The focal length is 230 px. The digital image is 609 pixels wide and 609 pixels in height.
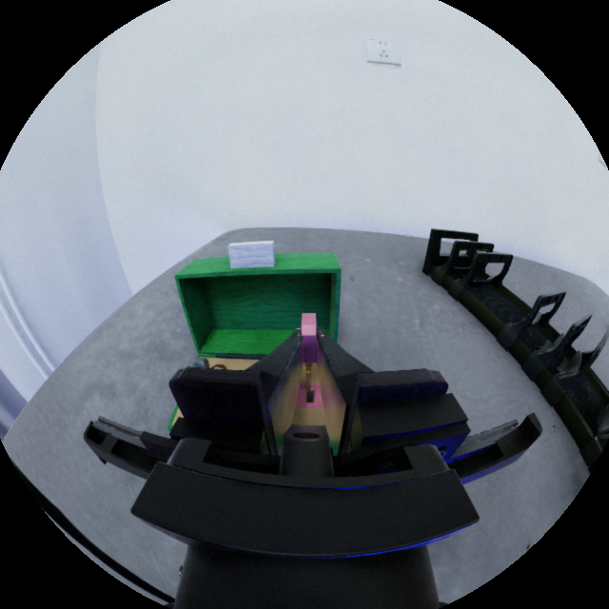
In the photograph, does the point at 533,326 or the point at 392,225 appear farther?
the point at 392,225

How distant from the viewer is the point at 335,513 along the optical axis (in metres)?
0.02

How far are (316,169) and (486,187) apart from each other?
0.45 m

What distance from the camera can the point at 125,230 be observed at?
719mm

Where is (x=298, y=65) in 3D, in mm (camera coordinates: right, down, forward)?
(-15, -586, 341)

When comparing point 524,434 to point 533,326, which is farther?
point 533,326

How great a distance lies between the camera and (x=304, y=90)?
0.38 metres

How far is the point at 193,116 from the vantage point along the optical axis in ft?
1.47

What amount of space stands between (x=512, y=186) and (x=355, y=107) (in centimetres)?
46.3

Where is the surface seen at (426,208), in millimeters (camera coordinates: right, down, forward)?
(310, -242, 489)

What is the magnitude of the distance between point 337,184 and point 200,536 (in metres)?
0.60

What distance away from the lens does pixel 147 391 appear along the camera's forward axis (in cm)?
16.7

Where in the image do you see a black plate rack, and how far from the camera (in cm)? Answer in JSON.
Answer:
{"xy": [506, 320], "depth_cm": 22.2}

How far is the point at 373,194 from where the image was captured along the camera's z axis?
50.5cm

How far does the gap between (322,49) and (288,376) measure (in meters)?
0.68

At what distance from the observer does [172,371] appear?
0.19 m

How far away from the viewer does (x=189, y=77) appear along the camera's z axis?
14.59 inches
